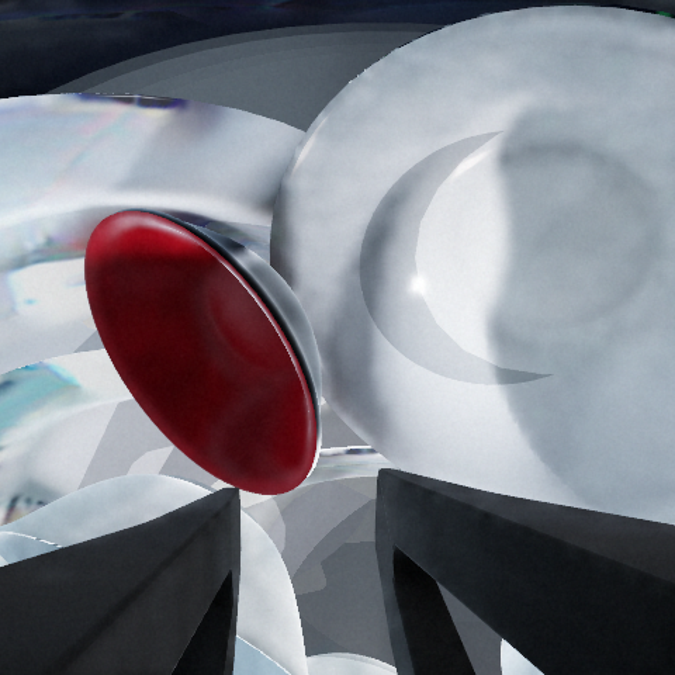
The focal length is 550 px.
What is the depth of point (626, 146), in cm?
13.7
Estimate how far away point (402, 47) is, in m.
0.113
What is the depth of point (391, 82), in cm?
12.2
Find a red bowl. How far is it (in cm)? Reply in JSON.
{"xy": [184, 297], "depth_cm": 18.8}
